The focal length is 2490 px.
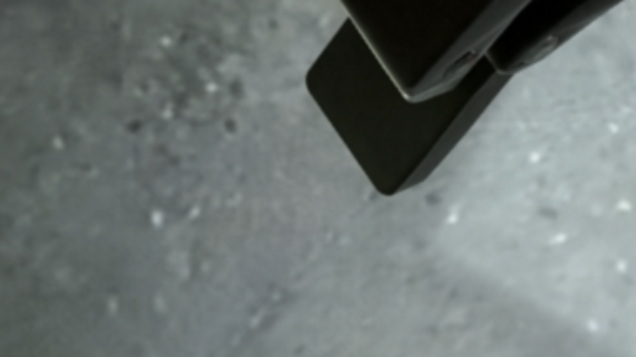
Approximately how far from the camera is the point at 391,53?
290mm

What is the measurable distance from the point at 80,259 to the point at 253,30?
0.069m

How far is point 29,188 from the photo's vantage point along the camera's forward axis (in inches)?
18.99

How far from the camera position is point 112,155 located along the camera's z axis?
492mm

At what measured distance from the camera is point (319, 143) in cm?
50.7

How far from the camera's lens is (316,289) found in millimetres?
489

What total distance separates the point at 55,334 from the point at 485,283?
0.293 feet

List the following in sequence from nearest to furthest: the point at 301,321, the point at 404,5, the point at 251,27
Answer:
1. the point at 404,5
2. the point at 301,321
3. the point at 251,27

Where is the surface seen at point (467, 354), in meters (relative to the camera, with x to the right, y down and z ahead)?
(0.029, 0.035, 0.490)

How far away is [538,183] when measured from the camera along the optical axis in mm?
517

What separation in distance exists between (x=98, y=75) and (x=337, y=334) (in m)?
0.071

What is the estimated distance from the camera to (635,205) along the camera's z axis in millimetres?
521

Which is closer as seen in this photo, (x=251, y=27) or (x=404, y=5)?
(x=404, y=5)

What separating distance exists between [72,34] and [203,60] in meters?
0.027

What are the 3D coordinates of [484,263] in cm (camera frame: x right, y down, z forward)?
(3.4, 1.7, 50.3)

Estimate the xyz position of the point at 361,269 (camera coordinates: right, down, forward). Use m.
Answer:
(0.009, 0.018, 0.494)

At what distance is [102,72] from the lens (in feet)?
1.644

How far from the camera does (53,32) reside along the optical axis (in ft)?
1.650

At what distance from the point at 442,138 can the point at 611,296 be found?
0.183 metres

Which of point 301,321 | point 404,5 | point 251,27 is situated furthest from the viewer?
point 251,27

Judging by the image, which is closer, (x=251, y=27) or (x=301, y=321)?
(x=301, y=321)

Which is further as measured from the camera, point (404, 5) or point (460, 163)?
point (460, 163)
